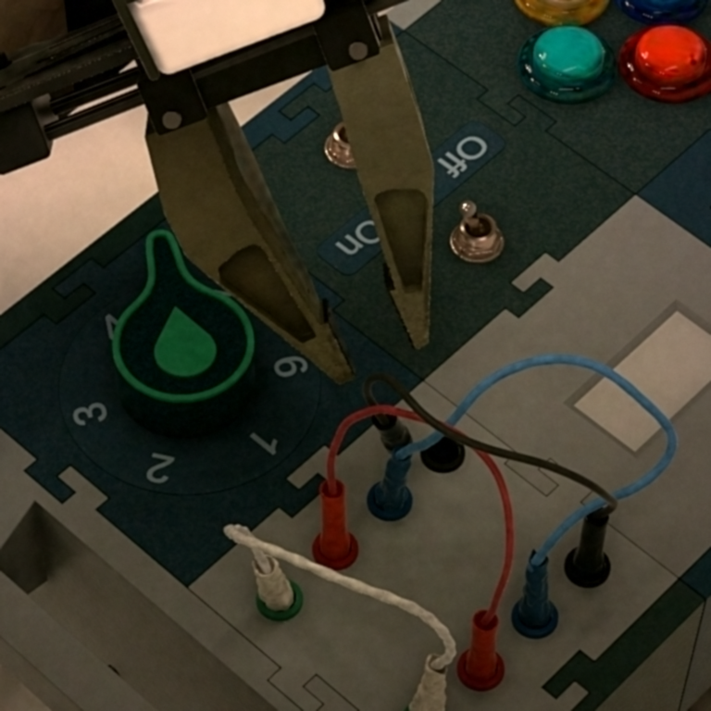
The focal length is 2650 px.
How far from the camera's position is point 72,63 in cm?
68.8

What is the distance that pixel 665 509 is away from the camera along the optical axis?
2.544 ft

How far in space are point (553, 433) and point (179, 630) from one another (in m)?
0.13

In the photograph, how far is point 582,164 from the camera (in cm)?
85.0

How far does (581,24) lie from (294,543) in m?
0.22

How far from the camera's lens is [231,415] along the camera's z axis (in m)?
0.79

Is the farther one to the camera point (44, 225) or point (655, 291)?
point (44, 225)

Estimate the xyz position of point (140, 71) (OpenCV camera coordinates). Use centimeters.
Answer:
(-5.9, -7.7, 72.0)

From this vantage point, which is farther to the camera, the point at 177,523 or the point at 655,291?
the point at 655,291

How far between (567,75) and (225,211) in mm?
198

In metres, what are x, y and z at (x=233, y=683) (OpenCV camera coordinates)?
(-0.034, 0.093, 0.748)

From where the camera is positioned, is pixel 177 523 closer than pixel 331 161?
Yes

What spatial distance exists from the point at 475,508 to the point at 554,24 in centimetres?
19.2

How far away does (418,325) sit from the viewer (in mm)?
731

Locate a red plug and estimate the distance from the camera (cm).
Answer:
[330,536], 75.3 cm

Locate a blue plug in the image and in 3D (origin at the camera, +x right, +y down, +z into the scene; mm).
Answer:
[394, 482], at (11, 36, 757)

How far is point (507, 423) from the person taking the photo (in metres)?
0.79

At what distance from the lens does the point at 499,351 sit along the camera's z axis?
31.78 inches

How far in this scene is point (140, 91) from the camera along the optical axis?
69.4 centimetres
